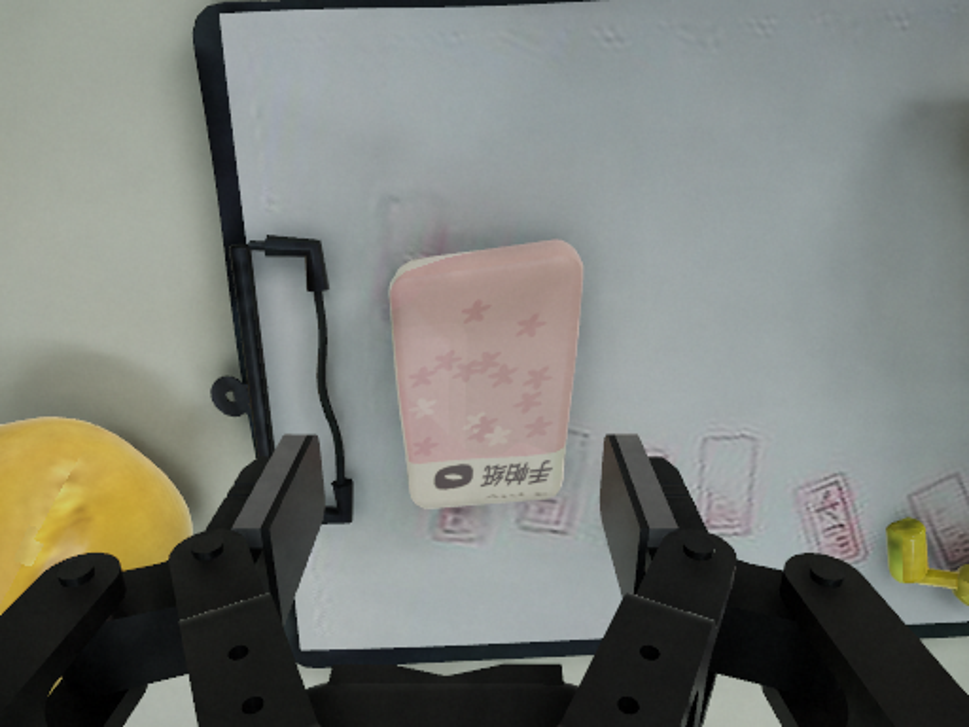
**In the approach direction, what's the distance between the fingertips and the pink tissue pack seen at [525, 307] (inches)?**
1.8 inches

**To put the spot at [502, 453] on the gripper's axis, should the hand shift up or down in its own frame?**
down

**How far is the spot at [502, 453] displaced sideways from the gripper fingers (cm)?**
1.0 centimetres right

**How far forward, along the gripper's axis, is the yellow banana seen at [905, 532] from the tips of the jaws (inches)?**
2.5 inches

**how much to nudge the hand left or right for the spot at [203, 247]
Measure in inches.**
3.2 inches left

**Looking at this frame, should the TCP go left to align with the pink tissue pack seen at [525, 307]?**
no

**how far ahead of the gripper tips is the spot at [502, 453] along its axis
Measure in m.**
0.044 metres

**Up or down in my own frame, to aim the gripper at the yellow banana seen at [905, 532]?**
down

